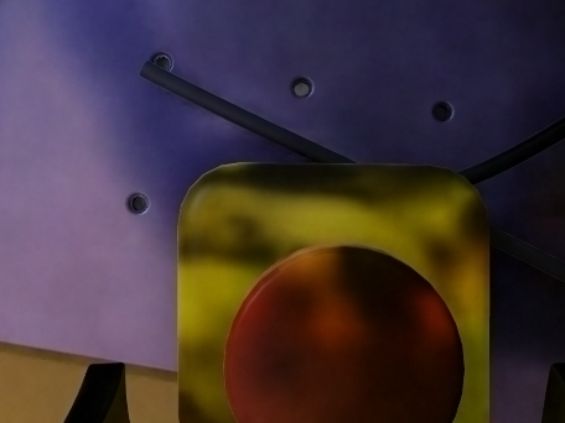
Input: Less than 20 cm between the lens and point x=330, y=294?
1: Yes
2: No
Output: 1: Yes
Input: What distance separates point x=67, y=369 from point x=400, y=244?
1: 11.5 cm
2: 5.8 cm
Output: 1: 11.5 cm
Input: which one closer to camera, point x=67, y=369 or point x=400, y=244?
1: point x=67, y=369
2: point x=400, y=244
Output: 2: point x=400, y=244
Input: Which is farther from the spot the photo was taken from, point x=544, y=412 or point x=17, y=145?
1: point x=544, y=412
2: point x=17, y=145
Output: 2: point x=17, y=145
Input: Does the gap between the lens and point x=539, y=324 exceed 10 cm?
1: No
2: Yes
Output: 2: Yes
Input: Please give distance of point x=544, y=412 from point x=330, y=294.
1: 1.4 cm
2: 0.7 cm
3: 6.3 cm
4: 3.0 cm
Output: 3: 6.3 cm
